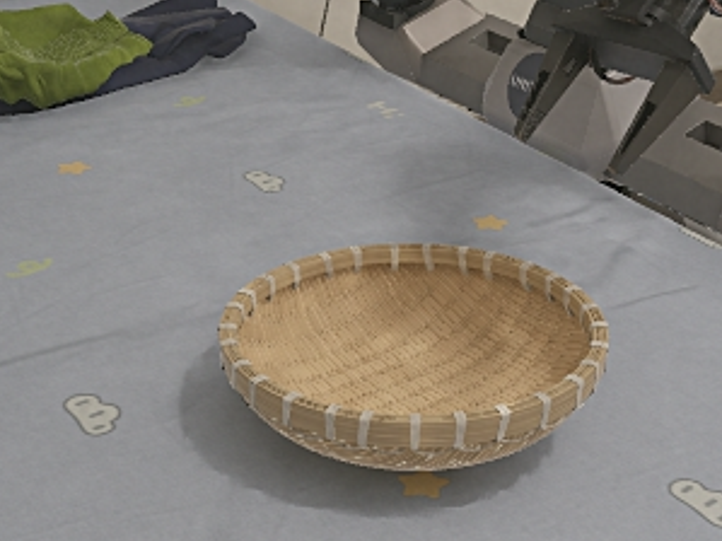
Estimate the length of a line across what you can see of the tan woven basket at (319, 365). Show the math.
Real size ≈ 26.8 cm
Opposite edges: (219, 357), (608, 357)
Size in pixels = 608 - 219 = 389 px
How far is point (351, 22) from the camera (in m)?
2.408
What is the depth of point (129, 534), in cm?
81.5
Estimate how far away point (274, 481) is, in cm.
87.1
